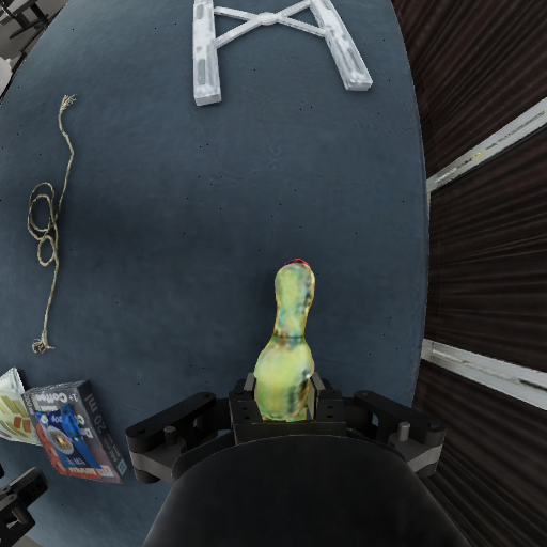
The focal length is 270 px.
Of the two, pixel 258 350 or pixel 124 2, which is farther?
pixel 124 2

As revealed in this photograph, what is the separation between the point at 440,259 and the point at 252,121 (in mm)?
808

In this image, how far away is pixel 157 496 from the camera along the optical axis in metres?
0.23

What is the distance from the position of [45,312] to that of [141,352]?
0.460ft

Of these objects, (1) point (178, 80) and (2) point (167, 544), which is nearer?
(2) point (167, 544)

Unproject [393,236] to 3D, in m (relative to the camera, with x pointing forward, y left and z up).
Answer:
(0.249, -0.118, 0.036)

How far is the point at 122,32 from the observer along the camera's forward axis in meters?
0.26

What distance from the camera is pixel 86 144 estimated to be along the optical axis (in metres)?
0.25

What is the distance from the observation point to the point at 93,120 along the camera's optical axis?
9.92 inches

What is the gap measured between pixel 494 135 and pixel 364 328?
0.73 metres

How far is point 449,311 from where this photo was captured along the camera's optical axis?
0.70m

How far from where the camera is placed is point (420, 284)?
0.25 metres

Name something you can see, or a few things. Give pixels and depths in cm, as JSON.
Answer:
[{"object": "yellow rubber chicken", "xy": [294, 368], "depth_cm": 16.2}, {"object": "white folding laptop stand", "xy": [204, 69], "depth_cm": 23.9}, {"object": "beige string", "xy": [56, 246], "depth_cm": 23.9}, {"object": "printed box", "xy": [89, 420], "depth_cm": 20.6}]

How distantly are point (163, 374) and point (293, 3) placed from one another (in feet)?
1.72

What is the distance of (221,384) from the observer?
0.24 m

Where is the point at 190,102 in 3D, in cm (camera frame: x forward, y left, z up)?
(25.4, 9.3, 19.2)

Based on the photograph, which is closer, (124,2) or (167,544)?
(167,544)

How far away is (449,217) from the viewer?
2.548 feet
